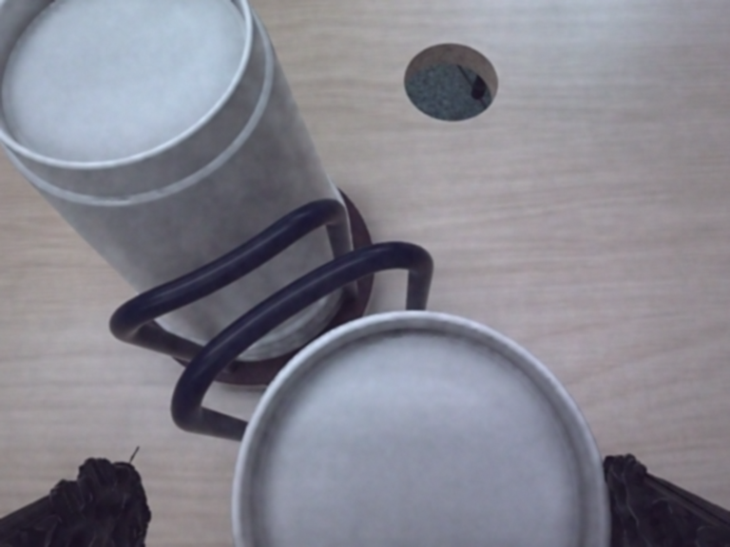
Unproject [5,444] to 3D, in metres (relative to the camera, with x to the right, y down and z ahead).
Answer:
(-0.157, 0.075, 0.231)

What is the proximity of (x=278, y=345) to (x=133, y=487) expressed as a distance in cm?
12.8

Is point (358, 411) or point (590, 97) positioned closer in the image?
point (358, 411)

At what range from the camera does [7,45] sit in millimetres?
117

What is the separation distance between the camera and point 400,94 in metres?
0.285

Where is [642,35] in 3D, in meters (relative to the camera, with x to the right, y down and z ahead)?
(0.154, -0.132, 0.294)

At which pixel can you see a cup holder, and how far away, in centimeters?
[181,291], 11.5 centimeters

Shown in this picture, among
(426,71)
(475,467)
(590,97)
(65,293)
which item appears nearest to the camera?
(475,467)

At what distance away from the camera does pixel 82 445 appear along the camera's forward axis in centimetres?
23.0

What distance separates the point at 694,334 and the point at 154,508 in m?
0.249

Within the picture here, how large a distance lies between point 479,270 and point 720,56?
0.608ft

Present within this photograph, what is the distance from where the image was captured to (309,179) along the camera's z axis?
0.152m

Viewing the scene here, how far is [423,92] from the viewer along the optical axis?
3.433ft

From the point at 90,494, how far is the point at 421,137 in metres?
0.238

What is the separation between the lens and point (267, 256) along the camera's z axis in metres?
0.120

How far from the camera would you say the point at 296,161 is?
13.9cm

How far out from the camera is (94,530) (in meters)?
0.070

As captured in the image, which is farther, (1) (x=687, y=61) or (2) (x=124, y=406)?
(1) (x=687, y=61)
